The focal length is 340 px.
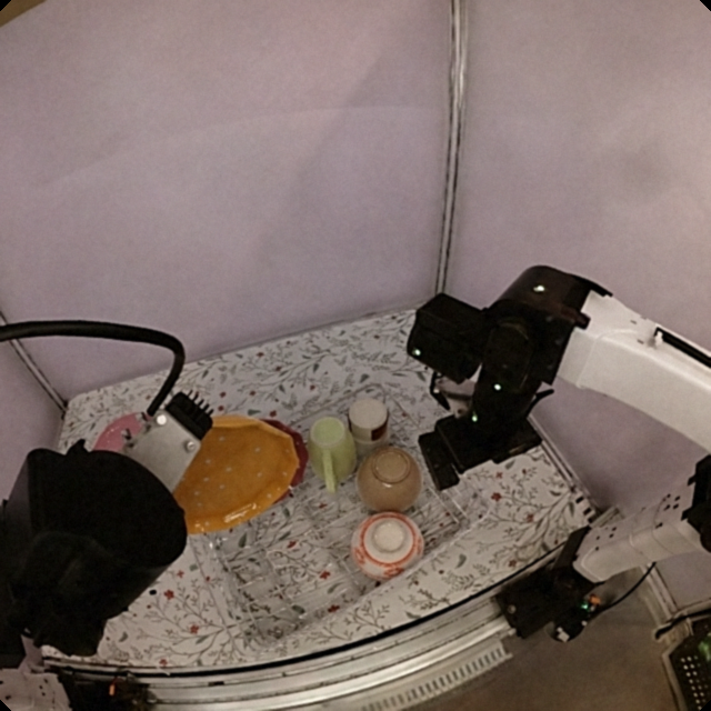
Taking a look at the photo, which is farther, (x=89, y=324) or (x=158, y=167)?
(x=158, y=167)

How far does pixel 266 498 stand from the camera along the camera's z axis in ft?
1.321

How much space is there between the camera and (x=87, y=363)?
2.389 ft

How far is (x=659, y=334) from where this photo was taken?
155 mm

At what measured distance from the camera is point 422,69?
54.8 centimetres

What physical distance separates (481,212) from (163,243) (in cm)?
72.2

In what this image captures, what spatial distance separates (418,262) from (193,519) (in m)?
0.809

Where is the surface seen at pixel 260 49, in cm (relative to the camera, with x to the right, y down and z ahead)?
(-17.7, -57.1, 43.8)

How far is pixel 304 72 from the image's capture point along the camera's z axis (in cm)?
49.8

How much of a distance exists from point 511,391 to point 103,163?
772 millimetres

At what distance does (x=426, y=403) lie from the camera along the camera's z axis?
71.1 cm

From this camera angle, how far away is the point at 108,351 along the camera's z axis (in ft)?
2.417

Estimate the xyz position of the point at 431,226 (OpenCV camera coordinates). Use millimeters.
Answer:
(201, -341, 841)

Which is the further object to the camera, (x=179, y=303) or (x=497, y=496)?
(x=179, y=303)

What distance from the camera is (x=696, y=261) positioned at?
278mm

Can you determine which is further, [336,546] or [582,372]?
[336,546]

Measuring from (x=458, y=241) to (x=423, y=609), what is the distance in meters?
0.834
